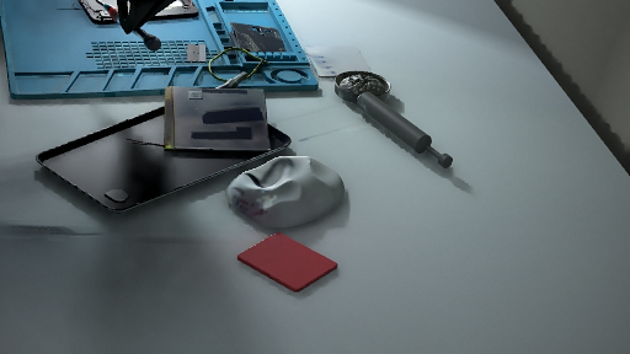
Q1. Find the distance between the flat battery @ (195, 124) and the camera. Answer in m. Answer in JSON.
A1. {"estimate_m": 1.25}

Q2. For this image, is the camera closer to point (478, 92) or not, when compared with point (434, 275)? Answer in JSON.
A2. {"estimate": false}

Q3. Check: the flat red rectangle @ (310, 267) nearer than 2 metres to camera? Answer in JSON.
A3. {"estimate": true}

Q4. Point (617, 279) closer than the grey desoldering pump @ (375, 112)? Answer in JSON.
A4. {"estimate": true}

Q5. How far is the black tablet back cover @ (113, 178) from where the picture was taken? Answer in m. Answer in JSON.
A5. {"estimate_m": 1.17}

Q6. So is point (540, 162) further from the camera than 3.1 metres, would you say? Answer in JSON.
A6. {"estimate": false}

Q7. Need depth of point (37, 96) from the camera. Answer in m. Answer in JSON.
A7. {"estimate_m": 1.28}

